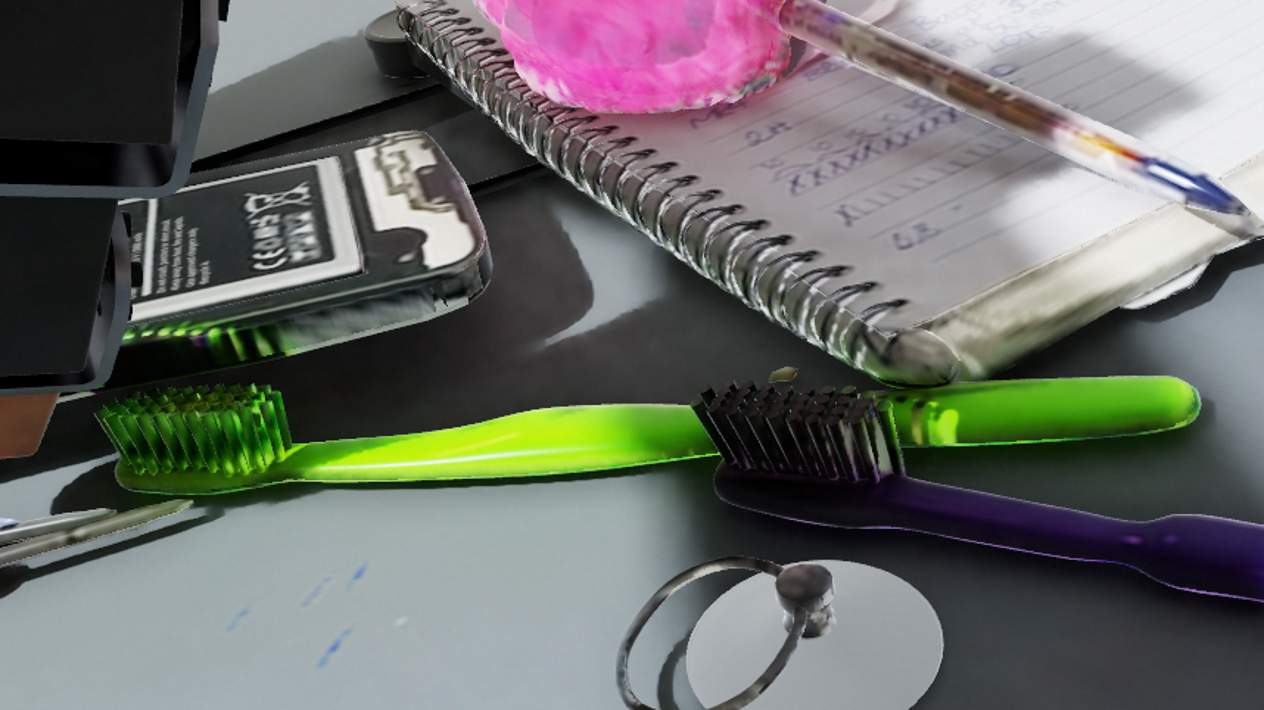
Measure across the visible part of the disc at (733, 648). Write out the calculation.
Real span ≈ 4.1 cm
Opposite edges: (620, 643), (941, 658)
Apparent span = sqrt((941 - 620)^2 + (658 - 643)^2) = 321 px
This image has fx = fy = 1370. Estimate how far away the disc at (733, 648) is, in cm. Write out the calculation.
Distance = focal length * real span / apparent span = 1370 * 4.1 / 321 = 17.5 cm
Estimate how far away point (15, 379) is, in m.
0.196
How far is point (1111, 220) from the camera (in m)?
0.233
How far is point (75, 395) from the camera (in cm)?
23.2
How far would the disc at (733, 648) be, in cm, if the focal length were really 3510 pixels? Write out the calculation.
Distance = focal length * real span / apparent span = 3510 * 4.1 / 321 = 44.8 cm
